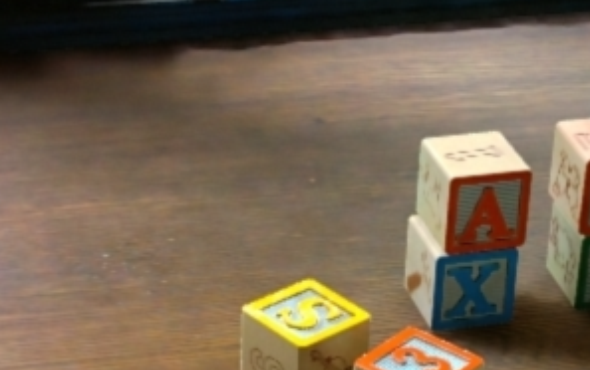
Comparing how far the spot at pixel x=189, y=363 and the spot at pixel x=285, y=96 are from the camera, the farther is the spot at pixel x=285, y=96.
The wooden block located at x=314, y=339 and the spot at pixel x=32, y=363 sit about 101 mm from each other.
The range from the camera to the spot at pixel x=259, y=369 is 623 mm.
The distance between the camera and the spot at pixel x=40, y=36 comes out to 865 mm.
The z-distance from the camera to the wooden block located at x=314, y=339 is 606 mm.
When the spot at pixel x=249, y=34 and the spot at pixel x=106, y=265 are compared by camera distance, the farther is the spot at pixel x=249, y=34.
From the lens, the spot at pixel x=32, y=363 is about 646 mm away.
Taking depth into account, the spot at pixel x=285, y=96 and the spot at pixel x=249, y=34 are 65 mm apart.
